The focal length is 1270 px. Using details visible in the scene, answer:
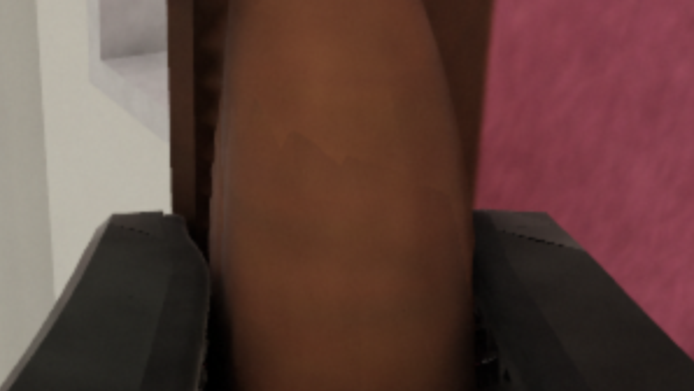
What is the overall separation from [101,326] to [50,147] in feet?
1.38

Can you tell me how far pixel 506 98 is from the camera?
88 mm

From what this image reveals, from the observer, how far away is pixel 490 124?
0.285 feet

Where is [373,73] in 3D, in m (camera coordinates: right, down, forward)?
(0.001, -0.006, 0.062)

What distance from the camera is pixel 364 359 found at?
5.9 cm

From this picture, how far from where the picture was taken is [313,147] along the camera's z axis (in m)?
0.06

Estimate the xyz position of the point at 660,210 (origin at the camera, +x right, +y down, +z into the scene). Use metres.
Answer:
(0.028, 0.001, 0.116)

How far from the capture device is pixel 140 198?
0.40m

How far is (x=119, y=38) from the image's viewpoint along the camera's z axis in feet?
0.97

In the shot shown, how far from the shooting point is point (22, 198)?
0.49 metres

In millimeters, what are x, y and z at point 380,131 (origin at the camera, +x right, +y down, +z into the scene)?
(2, -3, 61)

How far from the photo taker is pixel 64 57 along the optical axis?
1.427 ft

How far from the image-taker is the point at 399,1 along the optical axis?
0.215 ft

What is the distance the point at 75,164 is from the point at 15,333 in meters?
0.10
